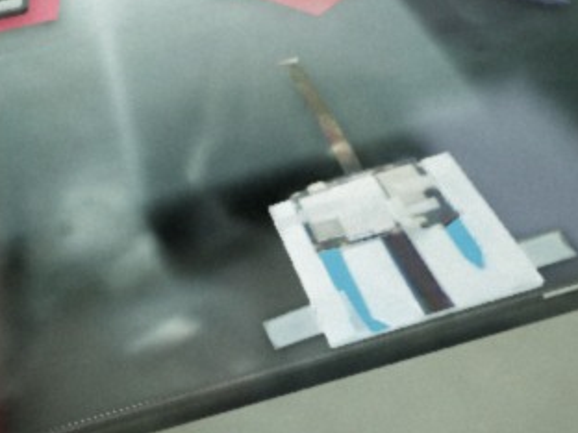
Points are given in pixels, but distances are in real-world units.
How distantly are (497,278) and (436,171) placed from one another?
0.090 metres

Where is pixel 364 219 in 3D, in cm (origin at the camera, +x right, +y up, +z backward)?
(4.8, -0.2, -42.2)

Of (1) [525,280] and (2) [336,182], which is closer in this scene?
(1) [525,280]

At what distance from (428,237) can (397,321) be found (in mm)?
64

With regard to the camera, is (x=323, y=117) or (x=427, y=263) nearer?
(x=427, y=263)

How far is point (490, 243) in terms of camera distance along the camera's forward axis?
0.404 meters

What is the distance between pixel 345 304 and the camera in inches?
15.15

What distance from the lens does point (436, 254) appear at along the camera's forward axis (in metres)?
0.404

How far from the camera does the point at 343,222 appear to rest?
1.381ft

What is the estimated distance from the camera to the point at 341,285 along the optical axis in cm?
39.3

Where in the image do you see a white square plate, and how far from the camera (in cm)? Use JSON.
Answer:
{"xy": [423, 228], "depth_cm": 41.8}

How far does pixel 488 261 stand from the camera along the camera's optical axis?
0.398 metres

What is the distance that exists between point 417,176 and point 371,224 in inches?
2.05

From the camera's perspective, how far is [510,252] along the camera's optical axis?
15.71 inches

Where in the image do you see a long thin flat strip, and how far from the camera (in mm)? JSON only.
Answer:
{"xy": [341, 152], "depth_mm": 470}

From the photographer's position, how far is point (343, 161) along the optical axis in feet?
1.521

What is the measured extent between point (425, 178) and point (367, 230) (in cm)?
5.9

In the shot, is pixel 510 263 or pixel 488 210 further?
pixel 488 210

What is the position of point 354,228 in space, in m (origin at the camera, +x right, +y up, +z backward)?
(0.041, -0.008, -0.417)
